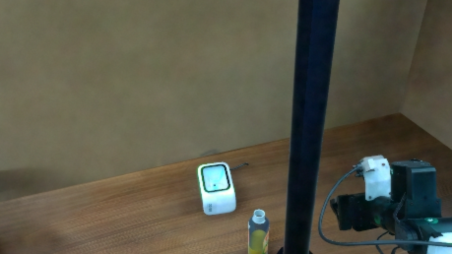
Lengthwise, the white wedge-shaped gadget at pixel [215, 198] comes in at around 13.9 centimetres.
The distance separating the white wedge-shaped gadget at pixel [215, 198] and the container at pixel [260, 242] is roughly 21.5 centimetres.
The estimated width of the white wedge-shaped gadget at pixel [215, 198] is 8.8 centimetres.
